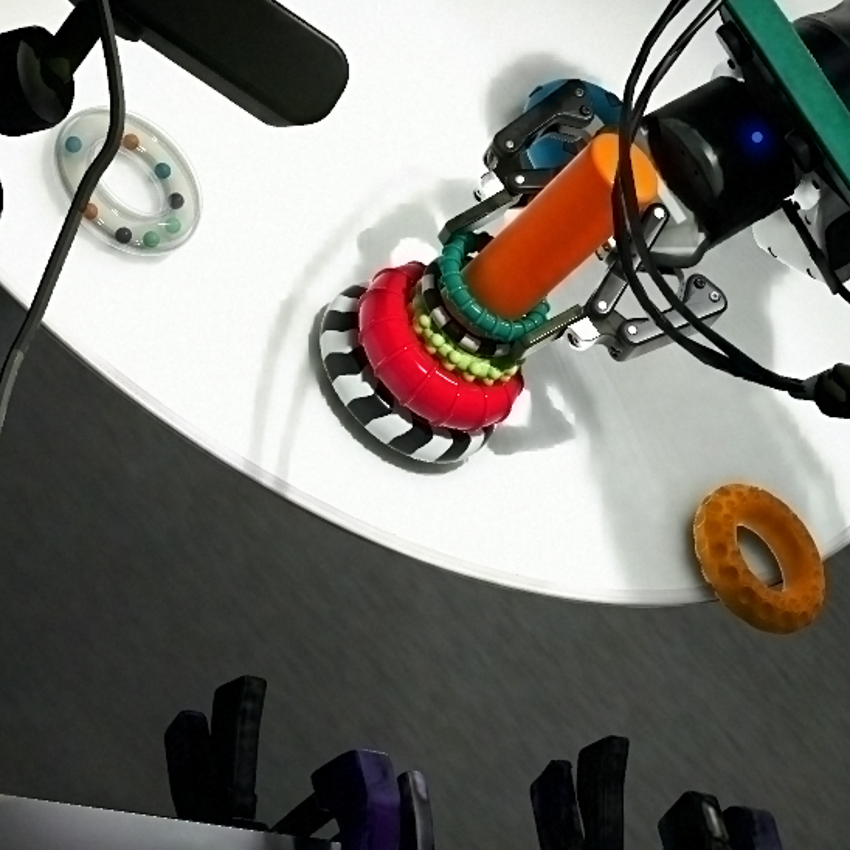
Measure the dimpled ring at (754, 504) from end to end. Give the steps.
True size ≈ 8.8 cm
Edge pixels: (717, 488), (801, 629)
Size in the image = sqrt((801 - 717)^2 + (629 - 488)^2) = 164 px
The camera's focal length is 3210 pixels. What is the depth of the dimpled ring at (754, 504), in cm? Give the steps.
Distance from the camera = focal length * true size / size in the image = 3210 * 8.8 / 164 = 172.2 cm
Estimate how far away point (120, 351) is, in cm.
152.8
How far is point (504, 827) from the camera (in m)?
3.101
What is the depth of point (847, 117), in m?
1.540
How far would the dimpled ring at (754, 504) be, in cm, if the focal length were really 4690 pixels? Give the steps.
Distance from the camera = focal length * true size / size in the image = 4690 * 8.8 / 164 = 251.7 cm
